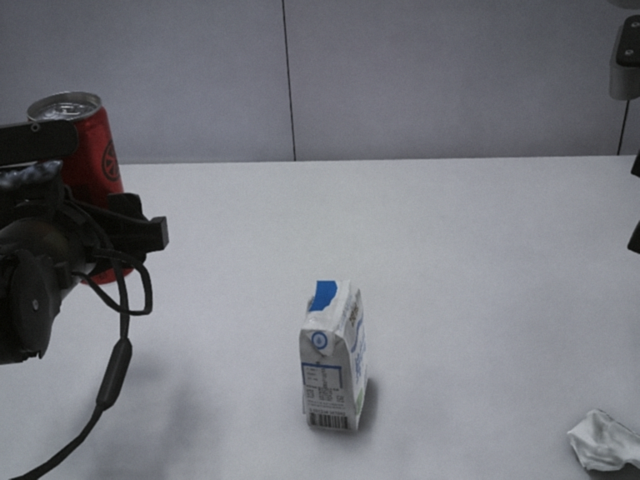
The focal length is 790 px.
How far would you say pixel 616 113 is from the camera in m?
0.940

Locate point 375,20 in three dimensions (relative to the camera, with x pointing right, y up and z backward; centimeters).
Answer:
(6.3, 25.0, -89.5)

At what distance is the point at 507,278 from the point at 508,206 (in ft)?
0.440

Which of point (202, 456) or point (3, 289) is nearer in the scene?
point (3, 289)

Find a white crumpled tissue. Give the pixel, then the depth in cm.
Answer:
(592,442), 58.9 cm

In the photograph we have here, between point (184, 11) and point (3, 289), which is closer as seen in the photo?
point (3, 289)

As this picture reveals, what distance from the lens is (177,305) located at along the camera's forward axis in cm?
78.1

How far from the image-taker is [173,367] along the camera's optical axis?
2.324 feet

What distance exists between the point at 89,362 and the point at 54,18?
17.19 inches

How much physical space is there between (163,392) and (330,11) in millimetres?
469

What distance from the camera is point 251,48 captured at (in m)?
0.928

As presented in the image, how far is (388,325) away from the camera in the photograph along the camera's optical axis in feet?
2.418

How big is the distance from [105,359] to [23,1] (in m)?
0.458

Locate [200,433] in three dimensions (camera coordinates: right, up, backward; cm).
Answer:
(-9.8, -15.8, -64.3)

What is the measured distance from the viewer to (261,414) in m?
0.656

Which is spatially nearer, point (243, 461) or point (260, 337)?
point (243, 461)

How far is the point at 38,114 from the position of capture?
571 mm

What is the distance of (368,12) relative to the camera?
0.890 meters
